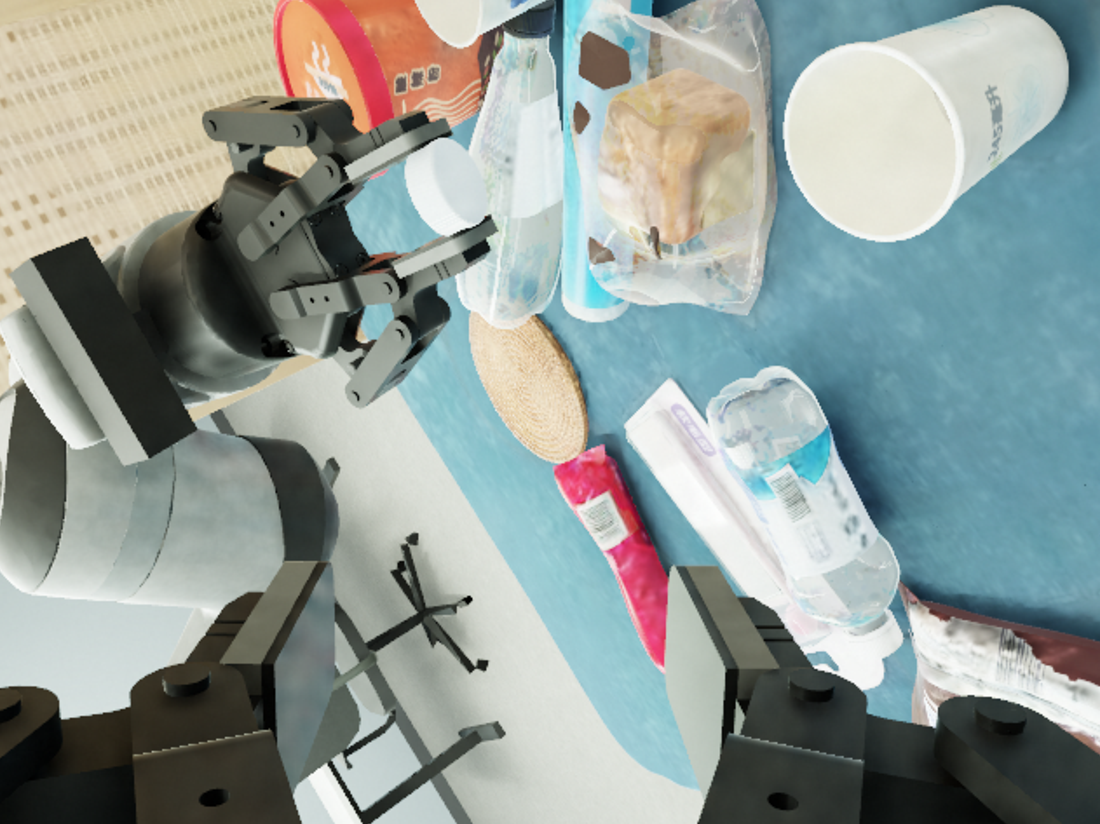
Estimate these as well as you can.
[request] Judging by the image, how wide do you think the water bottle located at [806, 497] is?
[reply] The true width of the water bottle located at [806, 497] is 5.5 cm.
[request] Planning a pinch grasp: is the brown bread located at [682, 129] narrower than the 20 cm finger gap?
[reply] yes
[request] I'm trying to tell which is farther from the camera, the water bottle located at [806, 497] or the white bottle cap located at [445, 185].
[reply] Between the white bottle cap located at [445, 185] and the water bottle located at [806, 497], the one that lies farther from the camera is the water bottle.
